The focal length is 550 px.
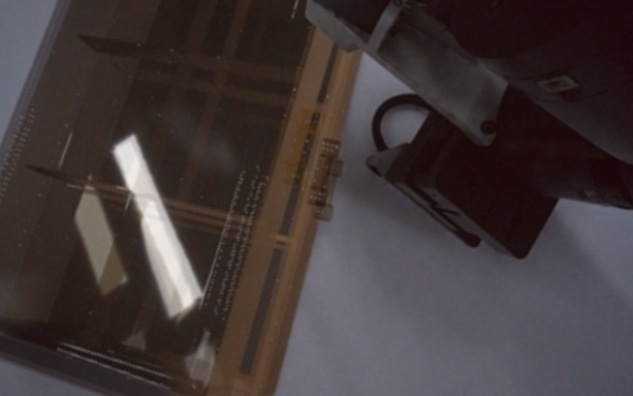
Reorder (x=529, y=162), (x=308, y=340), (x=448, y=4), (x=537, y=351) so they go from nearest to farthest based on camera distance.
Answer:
(x=448, y=4) → (x=529, y=162) → (x=537, y=351) → (x=308, y=340)

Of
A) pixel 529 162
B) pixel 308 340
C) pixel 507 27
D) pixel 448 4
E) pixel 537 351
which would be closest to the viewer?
pixel 507 27

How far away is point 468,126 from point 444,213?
0.046 m

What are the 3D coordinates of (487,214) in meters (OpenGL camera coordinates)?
(0.071, -0.007, -0.227)

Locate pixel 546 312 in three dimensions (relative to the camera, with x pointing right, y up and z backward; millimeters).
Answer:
(119, -59, -283)

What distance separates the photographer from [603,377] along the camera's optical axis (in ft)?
0.888

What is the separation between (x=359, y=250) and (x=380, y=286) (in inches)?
0.92

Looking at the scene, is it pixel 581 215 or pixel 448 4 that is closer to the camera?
pixel 448 4

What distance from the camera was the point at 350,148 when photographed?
0.328 m

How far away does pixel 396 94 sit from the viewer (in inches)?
13.04

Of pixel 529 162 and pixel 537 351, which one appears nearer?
pixel 529 162

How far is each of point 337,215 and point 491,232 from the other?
108 mm

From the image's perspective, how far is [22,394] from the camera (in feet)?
1.068

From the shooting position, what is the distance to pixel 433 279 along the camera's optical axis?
0.979 feet

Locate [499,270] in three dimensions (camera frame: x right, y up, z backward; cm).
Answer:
(9.8, -3.9, -29.3)

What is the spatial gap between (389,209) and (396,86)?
7.7cm

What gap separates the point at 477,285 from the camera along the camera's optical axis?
29.3cm

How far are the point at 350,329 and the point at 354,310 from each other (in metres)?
0.010

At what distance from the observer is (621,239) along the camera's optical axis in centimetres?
28.6

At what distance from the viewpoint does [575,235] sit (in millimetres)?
291

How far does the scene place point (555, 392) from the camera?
27.3 cm

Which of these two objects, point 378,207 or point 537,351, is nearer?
point 537,351

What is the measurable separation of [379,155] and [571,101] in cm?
16.3
